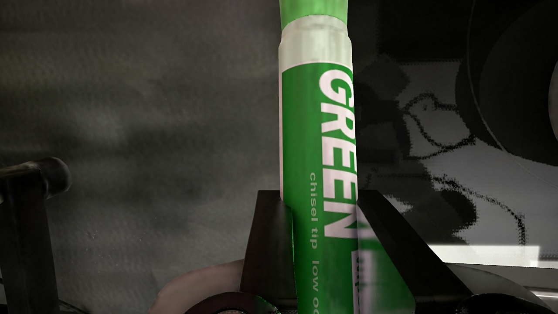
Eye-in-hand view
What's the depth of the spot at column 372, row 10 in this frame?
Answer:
17.4 cm
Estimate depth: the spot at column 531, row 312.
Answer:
3.0 cm
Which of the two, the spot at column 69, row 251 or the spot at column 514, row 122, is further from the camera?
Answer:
the spot at column 69, row 251
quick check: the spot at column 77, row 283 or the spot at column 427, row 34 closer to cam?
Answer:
the spot at column 427, row 34
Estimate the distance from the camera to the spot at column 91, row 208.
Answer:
25.8 cm
